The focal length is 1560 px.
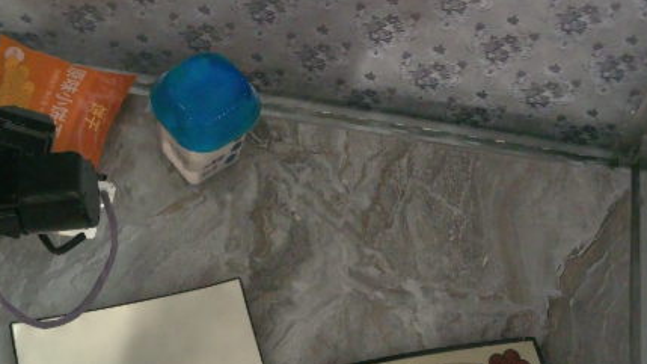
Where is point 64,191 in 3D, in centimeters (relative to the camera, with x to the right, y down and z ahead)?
(-20.6, 0.7, 123.8)

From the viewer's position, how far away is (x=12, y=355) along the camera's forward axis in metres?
1.384

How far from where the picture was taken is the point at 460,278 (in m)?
1.484

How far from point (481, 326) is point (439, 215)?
0.123 m

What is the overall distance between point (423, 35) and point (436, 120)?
5.81 inches

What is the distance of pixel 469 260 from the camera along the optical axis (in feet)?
4.905

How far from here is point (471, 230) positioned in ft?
4.961

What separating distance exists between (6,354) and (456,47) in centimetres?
51.7

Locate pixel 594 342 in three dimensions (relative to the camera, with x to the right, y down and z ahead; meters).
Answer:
(0.257, 0.151, 1.469)

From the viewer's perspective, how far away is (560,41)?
1492 mm

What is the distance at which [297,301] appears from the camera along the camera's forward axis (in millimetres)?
1449

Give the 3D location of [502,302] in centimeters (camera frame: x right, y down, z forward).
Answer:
(17.1, 11.5, 147.7)

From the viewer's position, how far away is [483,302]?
4.836 ft

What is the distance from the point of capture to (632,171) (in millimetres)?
1603

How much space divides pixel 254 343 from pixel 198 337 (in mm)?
51

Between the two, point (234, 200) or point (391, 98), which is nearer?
point (234, 200)

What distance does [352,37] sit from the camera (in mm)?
1519

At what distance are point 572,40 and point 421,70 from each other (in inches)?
6.19

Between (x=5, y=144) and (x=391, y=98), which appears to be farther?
(x=391, y=98)

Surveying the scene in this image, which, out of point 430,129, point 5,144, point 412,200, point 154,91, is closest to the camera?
point 5,144

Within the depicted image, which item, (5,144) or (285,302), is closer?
(5,144)

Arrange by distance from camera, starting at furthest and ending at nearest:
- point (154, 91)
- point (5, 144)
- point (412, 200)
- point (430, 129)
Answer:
point (430, 129), point (412, 200), point (154, 91), point (5, 144)

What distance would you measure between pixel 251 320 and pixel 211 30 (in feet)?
1.001
